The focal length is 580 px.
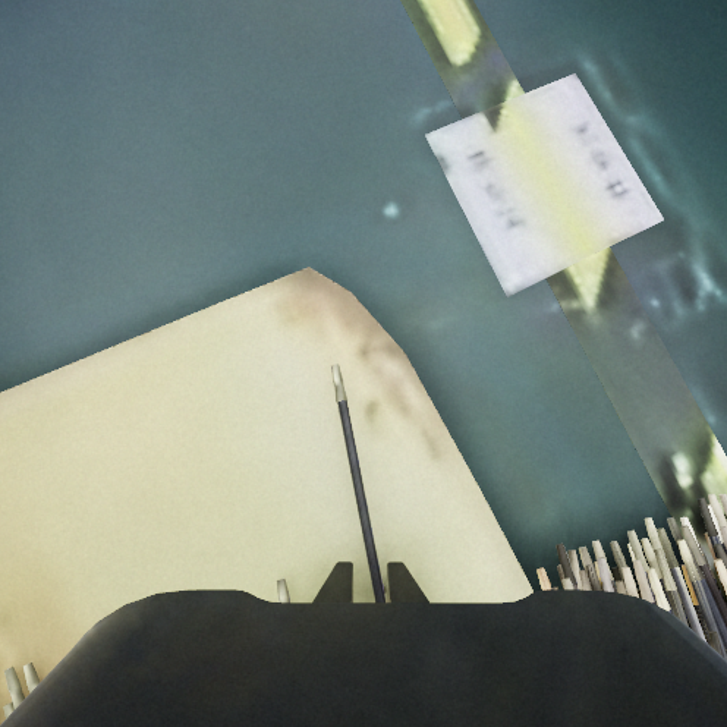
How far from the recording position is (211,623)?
3.5 centimetres

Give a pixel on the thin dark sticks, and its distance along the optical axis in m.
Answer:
(570, 560), 0.155 m

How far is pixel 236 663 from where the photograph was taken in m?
0.031

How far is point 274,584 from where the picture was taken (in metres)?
0.150

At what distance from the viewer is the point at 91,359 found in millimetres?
160

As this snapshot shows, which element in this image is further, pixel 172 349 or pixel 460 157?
pixel 460 157

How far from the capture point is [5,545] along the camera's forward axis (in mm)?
148

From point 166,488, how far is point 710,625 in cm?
14.6

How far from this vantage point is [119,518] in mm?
151

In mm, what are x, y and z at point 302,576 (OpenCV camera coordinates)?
(-16, 55, 151)

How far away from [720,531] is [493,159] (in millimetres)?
134

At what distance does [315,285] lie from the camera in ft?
0.554

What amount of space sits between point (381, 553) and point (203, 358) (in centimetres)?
7.2

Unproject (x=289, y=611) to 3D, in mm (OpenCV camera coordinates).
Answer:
(-5, 16, 37)

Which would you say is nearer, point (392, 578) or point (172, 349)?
point (392, 578)

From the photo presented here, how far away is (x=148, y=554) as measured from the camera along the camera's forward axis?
15.0 centimetres

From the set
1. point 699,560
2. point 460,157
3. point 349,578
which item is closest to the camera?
point 349,578

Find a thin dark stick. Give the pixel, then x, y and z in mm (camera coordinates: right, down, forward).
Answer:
[352, 465], at (-3, 27, 155)

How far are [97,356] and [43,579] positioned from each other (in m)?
0.059
